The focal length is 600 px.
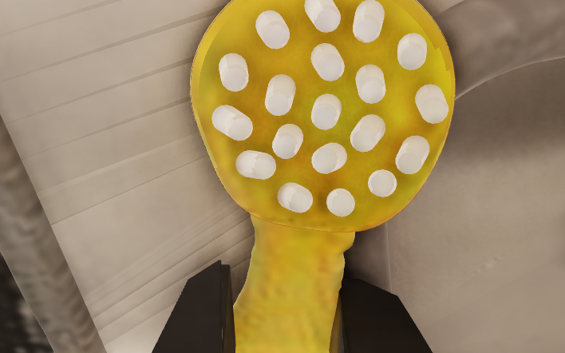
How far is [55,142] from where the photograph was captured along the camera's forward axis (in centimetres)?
10.3

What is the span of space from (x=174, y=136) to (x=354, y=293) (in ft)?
0.14

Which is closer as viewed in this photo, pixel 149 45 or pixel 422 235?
pixel 149 45

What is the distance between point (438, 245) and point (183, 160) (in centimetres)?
11.3

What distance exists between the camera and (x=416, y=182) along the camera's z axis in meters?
0.09

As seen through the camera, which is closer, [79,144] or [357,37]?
[357,37]

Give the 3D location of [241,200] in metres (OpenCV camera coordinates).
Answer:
(-0.006, 0.004, 0.095)

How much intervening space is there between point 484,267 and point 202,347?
0.14 meters

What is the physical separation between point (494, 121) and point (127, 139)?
11.1cm

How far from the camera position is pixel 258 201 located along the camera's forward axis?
0.09 metres

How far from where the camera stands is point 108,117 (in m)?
0.10

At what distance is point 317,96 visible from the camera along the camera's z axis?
89 mm

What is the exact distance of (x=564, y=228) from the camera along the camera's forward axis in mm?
195

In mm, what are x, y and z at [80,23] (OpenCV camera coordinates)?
(-31, -24, 93)

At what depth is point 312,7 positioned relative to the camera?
0.08 metres

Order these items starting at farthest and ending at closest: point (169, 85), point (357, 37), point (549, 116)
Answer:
point (549, 116), point (169, 85), point (357, 37)

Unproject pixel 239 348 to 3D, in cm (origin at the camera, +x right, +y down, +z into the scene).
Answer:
(-0.9, 3.6, 12.7)

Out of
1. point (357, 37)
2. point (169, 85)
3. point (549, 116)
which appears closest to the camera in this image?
point (357, 37)

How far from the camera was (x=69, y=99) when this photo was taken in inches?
3.90

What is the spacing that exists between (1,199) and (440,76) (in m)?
0.07

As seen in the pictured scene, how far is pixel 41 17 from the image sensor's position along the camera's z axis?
0.301 feet

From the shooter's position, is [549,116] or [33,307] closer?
[33,307]
